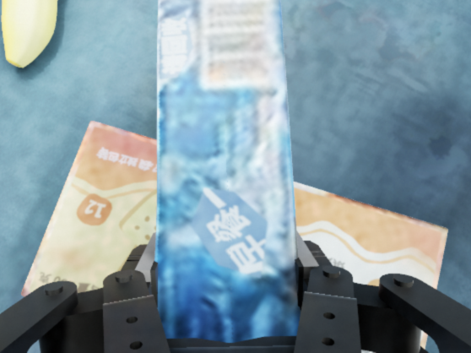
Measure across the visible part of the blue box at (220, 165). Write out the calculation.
Real size: about 4.7 cm
Endpoints: (157, 168), (291, 162)
Apparent size = sqrt((291 - 157)^2 + (168 - 162)^2) = 134 px
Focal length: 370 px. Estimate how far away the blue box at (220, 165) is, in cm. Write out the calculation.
Depth = focal length * real size / apparent size = 370 * 4.7 / 134 = 13.0 cm
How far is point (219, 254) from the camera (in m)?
0.123
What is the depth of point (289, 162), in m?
0.129
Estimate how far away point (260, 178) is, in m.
0.128
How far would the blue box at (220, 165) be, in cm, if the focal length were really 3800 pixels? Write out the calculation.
Depth = focal length * real size / apparent size = 3800 * 4.7 / 134 = 133.3 cm
